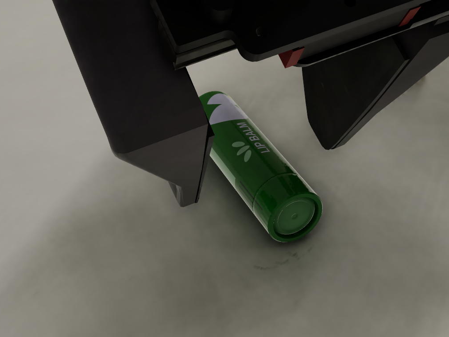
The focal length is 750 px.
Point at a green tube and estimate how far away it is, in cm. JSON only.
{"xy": [285, 203], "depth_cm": 22.7}
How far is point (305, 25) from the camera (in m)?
0.15
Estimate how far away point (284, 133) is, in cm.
28.2
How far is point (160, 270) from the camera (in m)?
0.24
